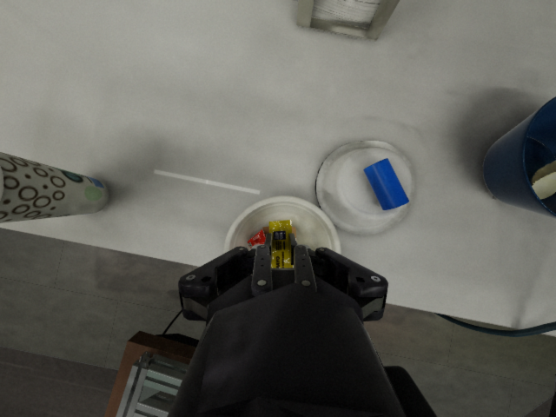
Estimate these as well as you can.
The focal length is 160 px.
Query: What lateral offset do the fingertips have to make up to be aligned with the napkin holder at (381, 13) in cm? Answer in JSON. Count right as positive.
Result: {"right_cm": 14.6}
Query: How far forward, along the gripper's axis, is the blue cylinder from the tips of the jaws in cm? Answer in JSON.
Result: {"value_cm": 1.4}
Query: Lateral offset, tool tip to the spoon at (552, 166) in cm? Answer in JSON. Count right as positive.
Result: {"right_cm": 42.1}
